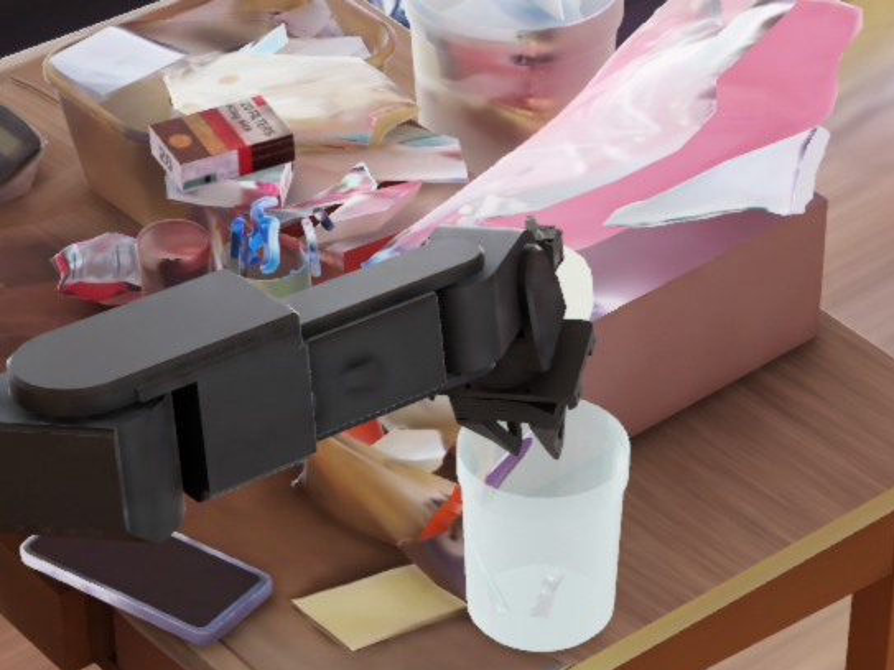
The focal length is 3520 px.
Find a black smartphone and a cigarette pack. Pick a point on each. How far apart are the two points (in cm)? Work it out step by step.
Black smartphone: at (181, 583), depth ≈ 243.0 cm
Cigarette pack: at (196, 155), depth ≈ 252.5 cm
Difference across the image ≈ 30.8 cm
Depth difference = 252.5 − 243.0 = 9.5 cm
Distance = √(difference across the image² + depth difference²) = √(30.8² + 9.5²) = 32.2 cm
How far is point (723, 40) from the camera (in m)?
2.436
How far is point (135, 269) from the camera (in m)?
2.661
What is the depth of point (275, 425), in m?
2.055
